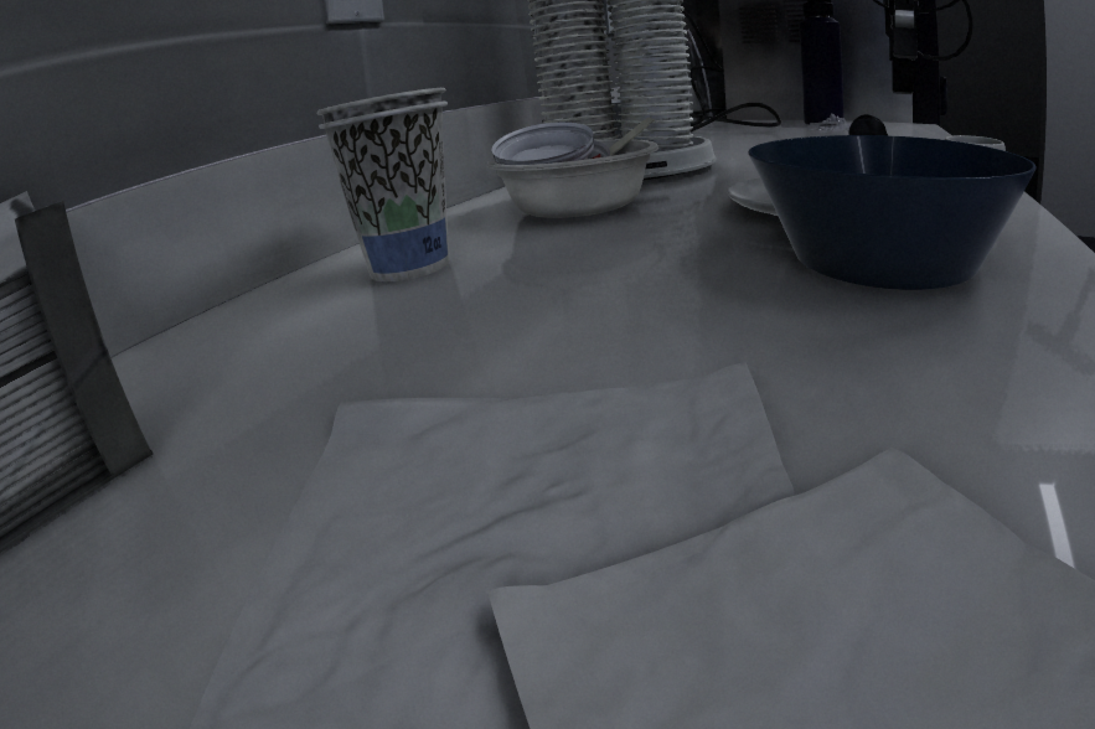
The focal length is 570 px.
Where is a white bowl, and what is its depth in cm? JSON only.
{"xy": [526, 189], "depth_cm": 46.3}
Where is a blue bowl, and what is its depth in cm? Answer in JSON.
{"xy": [895, 237], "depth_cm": 24.8}
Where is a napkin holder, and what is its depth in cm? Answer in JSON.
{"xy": [52, 241], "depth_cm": 13.7}
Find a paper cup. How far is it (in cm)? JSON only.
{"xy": [394, 133], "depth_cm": 32.4}
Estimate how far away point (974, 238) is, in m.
0.242
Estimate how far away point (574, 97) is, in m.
0.610
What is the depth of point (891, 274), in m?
0.264
